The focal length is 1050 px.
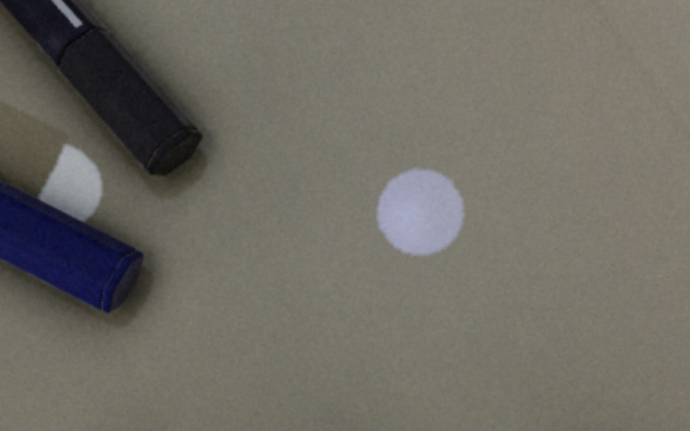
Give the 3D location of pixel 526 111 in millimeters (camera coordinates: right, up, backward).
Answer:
(34, 19, -192)

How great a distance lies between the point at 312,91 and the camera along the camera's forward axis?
192 millimetres

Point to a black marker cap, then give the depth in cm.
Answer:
(142, 128), 17.6 cm

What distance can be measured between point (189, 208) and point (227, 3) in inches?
1.61

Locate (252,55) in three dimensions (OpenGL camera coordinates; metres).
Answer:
(-0.017, 0.030, -0.193)

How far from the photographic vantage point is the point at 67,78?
183 millimetres

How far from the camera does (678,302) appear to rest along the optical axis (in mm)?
182

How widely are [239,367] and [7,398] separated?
0.124 ft

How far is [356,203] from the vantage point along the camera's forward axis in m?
0.185

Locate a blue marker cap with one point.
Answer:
[64, 263]

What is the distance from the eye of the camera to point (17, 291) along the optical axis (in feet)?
0.585

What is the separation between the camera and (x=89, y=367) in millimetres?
175

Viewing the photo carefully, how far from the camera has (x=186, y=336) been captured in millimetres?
177

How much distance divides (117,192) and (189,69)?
1.05 inches

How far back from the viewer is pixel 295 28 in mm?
195

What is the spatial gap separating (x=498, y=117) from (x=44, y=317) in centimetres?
8.7
